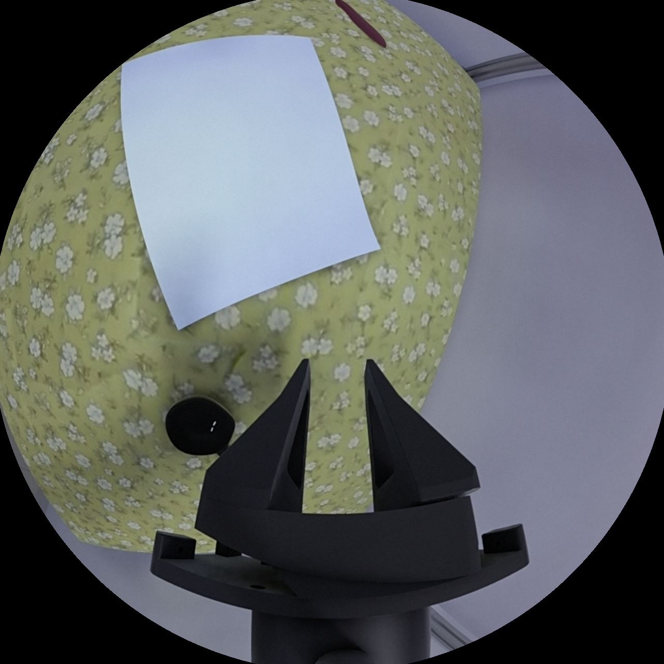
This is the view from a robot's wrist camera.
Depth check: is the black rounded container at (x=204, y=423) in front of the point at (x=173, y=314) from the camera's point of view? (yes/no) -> no
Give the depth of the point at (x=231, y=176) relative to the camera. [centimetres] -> It's roughly 15.4 centimetres from the lens.
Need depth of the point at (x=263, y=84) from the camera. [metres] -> Roughly 0.127 metres from the viewpoint.
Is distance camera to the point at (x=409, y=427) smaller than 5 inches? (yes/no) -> yes
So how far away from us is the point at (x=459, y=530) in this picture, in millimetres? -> Somewhere near 35 millimetres.
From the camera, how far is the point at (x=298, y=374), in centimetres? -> Depth: 9.9 centimetres.
